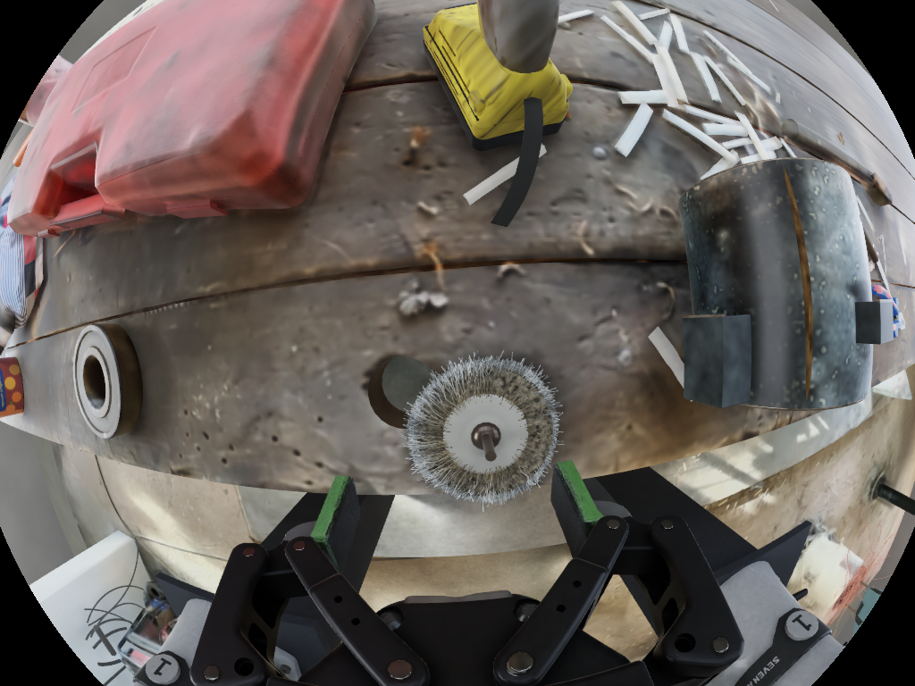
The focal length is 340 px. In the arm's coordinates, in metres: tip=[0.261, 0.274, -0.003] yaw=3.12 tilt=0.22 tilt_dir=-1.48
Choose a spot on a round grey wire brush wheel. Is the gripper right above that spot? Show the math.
Round grey wire brush wheel: at (477, 421)
Spot straight below the gripper: (454, 437)
Offset right in the picture ≈ 0.015 m
Offset up in the picture ≈ 0.010 m
Picture right, in the arm's axes = (cos(yaw), sin(yaw)) = (cos(3.12), sin(3.12)) = (-1.000, 0.022)
Picture up, in the arm's axes = (-sin(yaw), cos(yaw)) = (-0.022, -1.000)
Move = offset right × picture right + offset up × picture up = 0.015 × (-1.000, 0.022) + 0.010 × (-0.022, -1.000) = (-0.015, -0.010) m
Target = tip + move = (0.261, 0.274) + (-0.015, -0.010) = (0.246, 0.264) m
Length of the move = √((-0.015)² + (-0.010)²) = 0.018 m
Lined up (within 0.02 m)? 0.018 < 0.02, so yes
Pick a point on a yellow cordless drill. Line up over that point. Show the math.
Yellow cordless drill: at (476, 57)
Spot straight below the gripper: (454, 437)
Offset right in the picture ≈ 0.028 m
Offset up in the picture ≈ 0.224 m
Picture right, in the arm's axes = (cos(yaw), sin(yaw)) = (cos(3.12), sin(3.12)) = (-1.000, 0.022)
Picture up, in the arm's axes = (-sin(yaw), cos(yaw)) = (-0.022, -1.000)
Move = offset right × picture right + offset up × picture up = 0.028 × (-1.000, 0.022) + 0.224 × (-0.022, -1.000) = (-0.033, -0.223) m
Target = tip + move = (0.261, 0.274) + (-0.033, -0.223) = (0.228, 0.051) m
Length of the move = √((-0.033)² + (-0.223)²) = 0.225 m
Lined up to begin with (within 0.02 m)? 0.225 ≥ 0.02, so no
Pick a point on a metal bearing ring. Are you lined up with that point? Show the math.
Metal bearing ring: at (109, 368)
Spot straight below the gripper: (454, 437)
Offset right in the picture ≈ -0.306 m
Offset up in the picture ≈ 0.057 m
Picture right, in the arm's axes = (cos(yaw), sin(yaw)) = (cos(3.12), sin(3.12)) = (-1.000, 0.022)
Picture up, in the arm's axes = (-sin(yaw), cos(yaw)) = (-0.022, -1.000)
Move = offset right × picture right + offset up × picture up = -0.306 × (-1.000, 0.022) + 0.057 × (-0.022, -1.000) = (0.305, -0.064) m
Target = tip + move = (0.261, 0.274) + (0.305, -0.064) = (0.566, 0.210) m
Length of the move = √(0.305² + (-0.064)²) = 0.312 m
Lined up (within 0.02 m)? 0.312 ≥ 0.02, so no
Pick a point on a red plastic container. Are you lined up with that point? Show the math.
Red plastic container: at (151, 111)
Spot straight below the gripper: (454, 437)
Offset right in the picture ≈ -0.181 m
Offset up in the picture ≈ 0.225 m
Picture right, in the arm's axes = (cos(yaw), sin(yaw)) = (cos(3.12), sin(3.12)) = (-1.000, 0.022)
Picture up, in the arm's axes = (-sin(yaw), cos(yaw)) = (-0.022, -1.000)
Move = offset right × picture right + offset up × picture up = -0.181 × (-1.000, 0.022) + 0.225 × (-0.022, -1.000) = (0.176, -0.229) m
Target = tip + move = (0.261, 0.274) + (0.176, -0.229) = (0.437, 0.045) m
Length of the move = √(0.176² + (-0.229)²) = 0.289 m
Lined up (within 0.02 m)? 0.289 ≥ 0.02, so no
